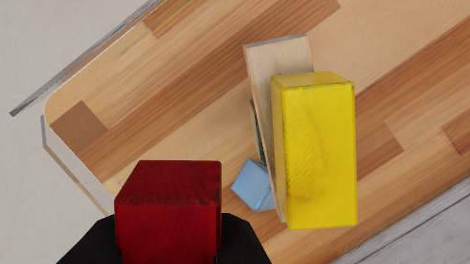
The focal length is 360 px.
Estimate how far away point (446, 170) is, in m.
0.28
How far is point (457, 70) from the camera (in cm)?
26.5
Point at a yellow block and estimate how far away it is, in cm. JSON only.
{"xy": [313, 111], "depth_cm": 14.0}
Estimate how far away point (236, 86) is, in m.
0.27
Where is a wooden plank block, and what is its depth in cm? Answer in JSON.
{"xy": [272, 57], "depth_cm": 16.5}
